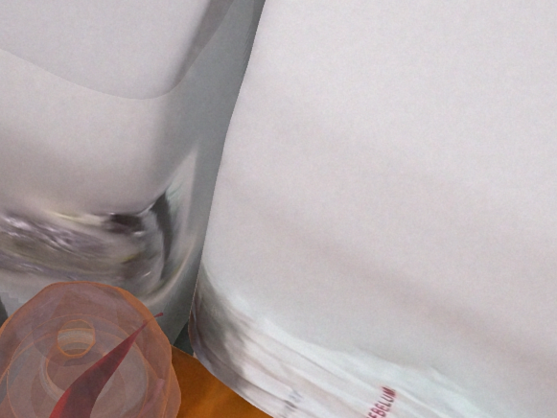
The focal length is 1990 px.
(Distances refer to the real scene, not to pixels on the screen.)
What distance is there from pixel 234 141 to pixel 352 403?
21.1 cm

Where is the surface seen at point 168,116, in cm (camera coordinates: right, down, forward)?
(-5.6, -4.7, 100.3)

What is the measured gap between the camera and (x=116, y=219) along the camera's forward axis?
1101 mm

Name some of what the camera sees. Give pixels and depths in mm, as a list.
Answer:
- translucent bottle (36, 398): 1017 mm

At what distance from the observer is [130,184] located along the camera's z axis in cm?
105.4

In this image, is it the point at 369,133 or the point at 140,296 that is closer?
the point at 369,133

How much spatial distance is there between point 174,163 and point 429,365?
0.182 meters

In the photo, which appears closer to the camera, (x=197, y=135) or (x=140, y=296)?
(x=197, y=135)

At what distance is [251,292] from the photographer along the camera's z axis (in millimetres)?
1037

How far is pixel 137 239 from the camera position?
1137mm

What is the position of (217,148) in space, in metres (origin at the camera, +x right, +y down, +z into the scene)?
(-0.036, -0.036, 1.181)

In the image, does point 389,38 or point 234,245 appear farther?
point 234,245

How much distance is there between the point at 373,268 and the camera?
94.1 centimetres

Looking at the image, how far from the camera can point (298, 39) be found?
33.84 inches

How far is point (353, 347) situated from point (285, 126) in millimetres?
175

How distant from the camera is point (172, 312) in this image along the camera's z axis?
1.356m

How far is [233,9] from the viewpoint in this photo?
101.0 cm

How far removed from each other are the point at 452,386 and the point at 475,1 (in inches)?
10.10
